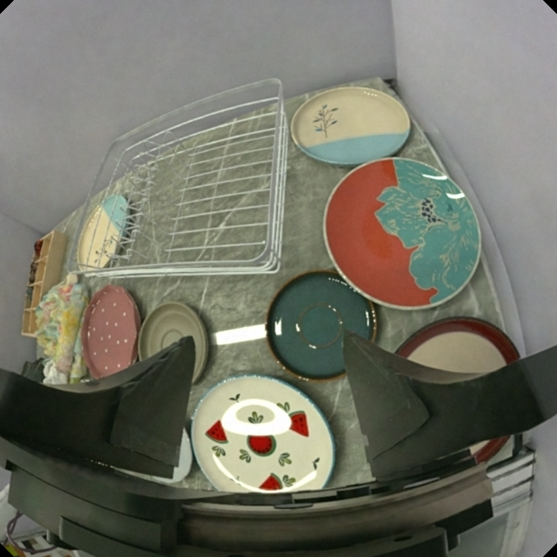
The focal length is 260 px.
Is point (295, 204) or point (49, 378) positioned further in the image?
point (49, 378)

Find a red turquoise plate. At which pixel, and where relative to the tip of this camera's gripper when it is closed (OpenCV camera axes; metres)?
(417, 230), offset (0.189, -0.089, 0.176)

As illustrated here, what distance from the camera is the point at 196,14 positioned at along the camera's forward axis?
0.847ft

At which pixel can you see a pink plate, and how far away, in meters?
[118, 312], 0.447 meters

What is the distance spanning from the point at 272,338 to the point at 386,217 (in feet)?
0.73

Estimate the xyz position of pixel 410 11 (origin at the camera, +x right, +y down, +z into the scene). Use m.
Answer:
(0.208, -0.419, 0.224)

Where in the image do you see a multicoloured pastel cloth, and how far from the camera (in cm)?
[67,353], 43.7 cm

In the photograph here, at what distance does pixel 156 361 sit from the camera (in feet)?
0.32

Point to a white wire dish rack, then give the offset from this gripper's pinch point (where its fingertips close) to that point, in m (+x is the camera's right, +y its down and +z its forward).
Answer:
(238, 89), offset (-0.058, -0.334, 0.215)

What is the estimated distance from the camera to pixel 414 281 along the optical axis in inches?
11.72

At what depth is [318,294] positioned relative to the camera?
339mm

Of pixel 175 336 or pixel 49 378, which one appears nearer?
pixel 175 336

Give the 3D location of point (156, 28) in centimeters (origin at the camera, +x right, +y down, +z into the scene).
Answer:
(-20.2, -41.4, 26.4)

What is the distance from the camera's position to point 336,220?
13.52 inches

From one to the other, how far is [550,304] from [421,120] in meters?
0.39

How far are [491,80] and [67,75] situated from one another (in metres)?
0.67

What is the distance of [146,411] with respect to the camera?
0.267 ft

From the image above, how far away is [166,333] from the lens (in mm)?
398

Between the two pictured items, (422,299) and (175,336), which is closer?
(422,299)

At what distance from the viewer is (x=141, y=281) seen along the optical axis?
17.97 inches

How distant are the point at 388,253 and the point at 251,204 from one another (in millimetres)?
227

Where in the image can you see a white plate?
(279, 426)
